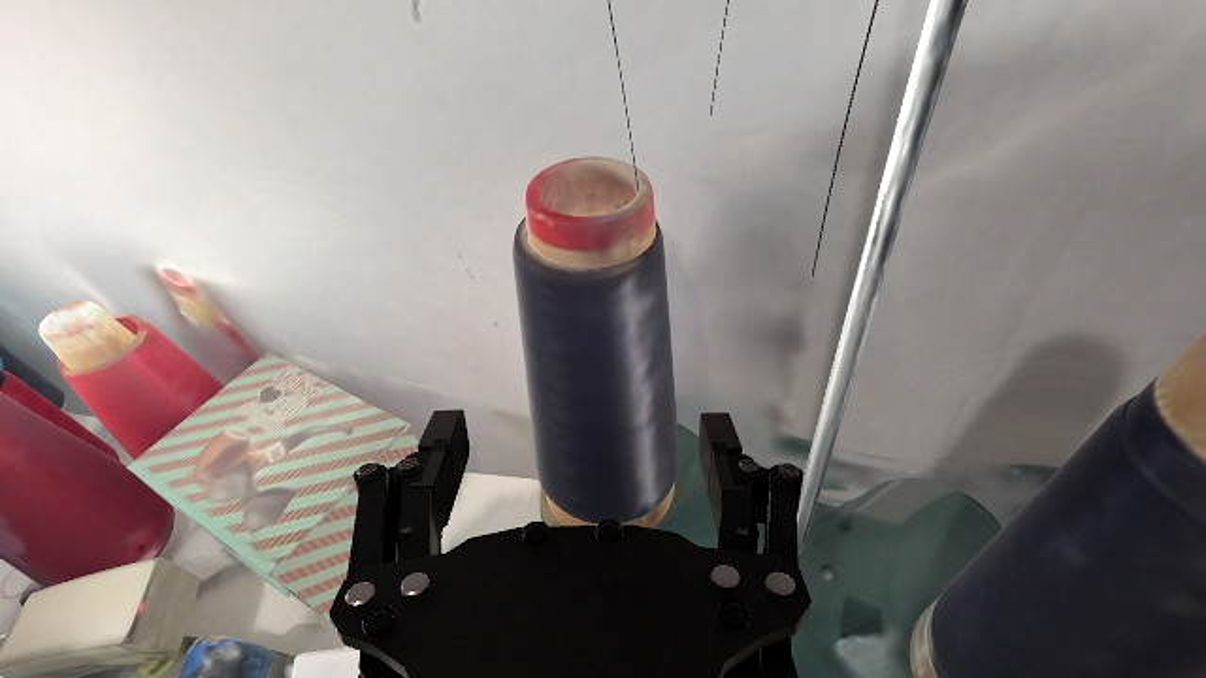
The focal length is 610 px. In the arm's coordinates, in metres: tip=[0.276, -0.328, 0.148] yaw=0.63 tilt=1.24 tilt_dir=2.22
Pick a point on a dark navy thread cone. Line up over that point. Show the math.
Dark navy thread cone: pixel (577, 375)
Where the gripper would land: (624, 663)
Gap right in the picture ~ -0.003 m
Gap up in the picture ~ 0.028 m
Picture right, in the arm's axes = (cos(yaw), sin(yaw)) = (cos(0.63), sin(0.63)) = (0.808, 0.589)
Picture up, in the arm's axes = (-sin(yaw), cos(yaw)) = (-0.589, 0.808)
Move = gap right * picture right + gap up * picture up = -0.003 * (0.808, 0.589) + 0.028 * (-0.589, 0.808) = (-0.019, 0.021) m
Target = tip + move = (0.276, -0.328) + (-0.019, 0.021) = (0.257, -0.307) m
Distance to move = sqrt((-0.019)**2 + 0.021**2) = 0.028 m
Lined up to begin with (within 0.02 m)? 0.028 >= 0.02, so no
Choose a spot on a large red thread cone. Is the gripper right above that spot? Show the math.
Large red thread cone: pixel (108, 358)
Where the gripper would land: (624, 663)
Gap right in the picture ~ -0.274 m
Gap up in the picture ~ 0.120 m
Picture right, in the arm's axes = (cos(yaw), sin(yaw)) = (cos(0.63), sin(0.63)) = (0.808, 0.589)
Picture up, in the arm's axes = (-sin(yaw), cos(yaw)) = (-0.589, 0.808)
Move = gap right * picture right + gap up * picture up = -0.274 * (0.808, 0.589) + 0.120 * (-0.589, 0.808) = (-0.292, -0.064) m
Target = tip + move = (0.276, -0.328) + (-0.292, -0.064) = (-0.016, -0.392) m
Distance to move = sqrt((-0.292)**2 + (-0.064)**2) = 0.299 m
Lined up (within 0.02 m)? 0.299 >= 0.02, so no
